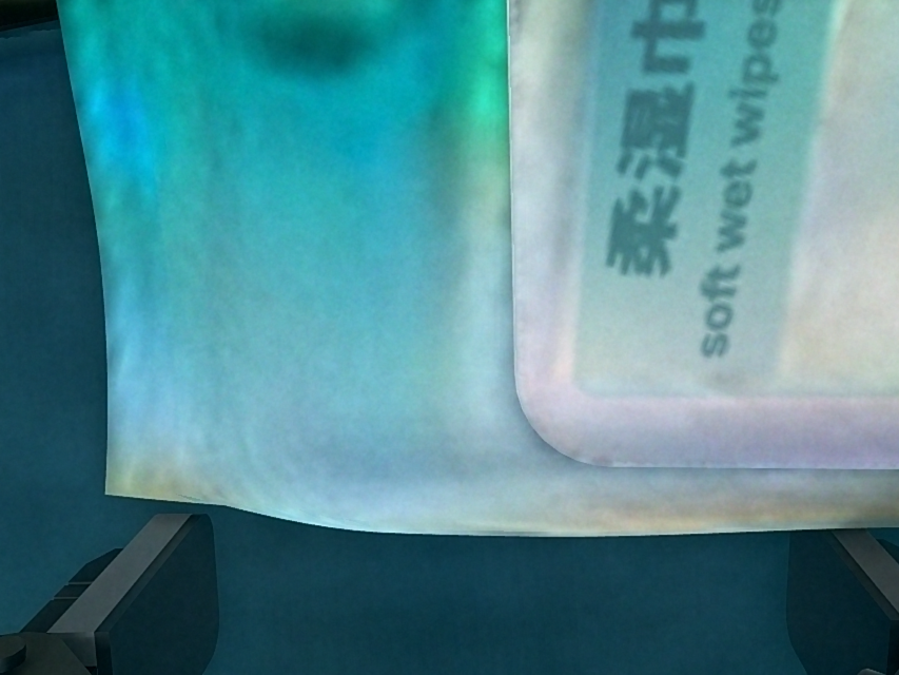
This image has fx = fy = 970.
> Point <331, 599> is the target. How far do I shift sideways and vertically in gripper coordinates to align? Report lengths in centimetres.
It's 2.9 cm to the left and 1.3 cm down in the gripper's frame.
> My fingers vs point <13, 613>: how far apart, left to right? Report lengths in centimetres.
Estimate: 8.3 cm to the left.
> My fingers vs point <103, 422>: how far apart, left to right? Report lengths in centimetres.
Estimate: 6.5 cm to the left.
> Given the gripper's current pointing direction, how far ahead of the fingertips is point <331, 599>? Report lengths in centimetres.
Close to 1.2 cm.
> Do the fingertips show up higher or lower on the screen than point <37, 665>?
In the photo, the fingertips appear higher than point <37, 665>.
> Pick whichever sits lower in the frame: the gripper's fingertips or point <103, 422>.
In the frame, the gripper's fingertips appear lower than point <103, 422>.
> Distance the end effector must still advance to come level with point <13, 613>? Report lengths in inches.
Approx. 0.5 in.
